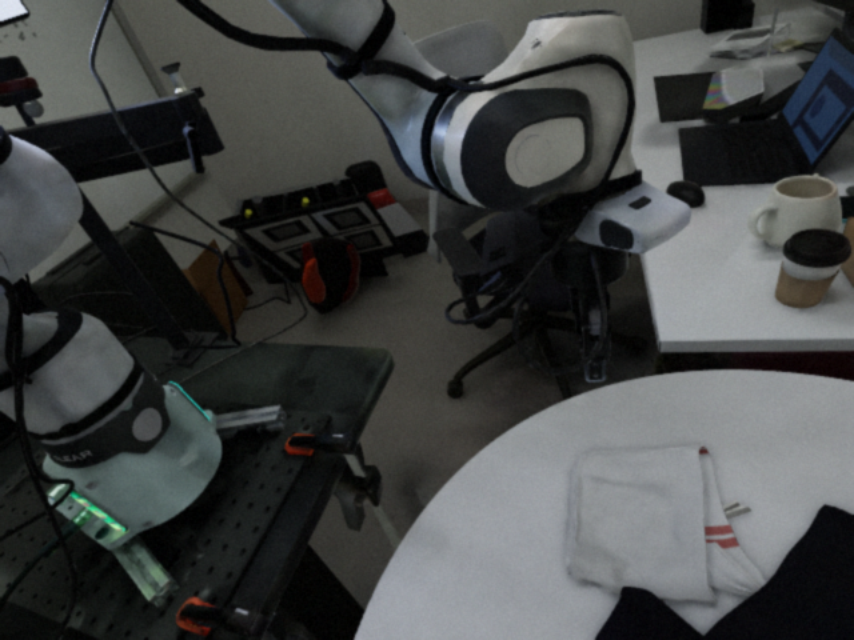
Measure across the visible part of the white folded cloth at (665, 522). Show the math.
True size ≈ 17.8 cm
Opposite edges: (665, 449), (665, 598)
Size in the image = 598 − 449 = 149 px
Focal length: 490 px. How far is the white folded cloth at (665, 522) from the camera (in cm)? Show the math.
Distance from the camera = focal length × true size ÷ size in the image = 490 × 17.8 ÷ 149 = 58.5 cm
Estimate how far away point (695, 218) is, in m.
1.012
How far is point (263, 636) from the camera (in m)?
0.473
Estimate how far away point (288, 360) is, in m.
0.789
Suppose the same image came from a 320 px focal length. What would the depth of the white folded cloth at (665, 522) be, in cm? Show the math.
Distance from the camera = focal length × true size ÷ size in the image = 320 × 17.8 ÷ 149 = 38.2 cm
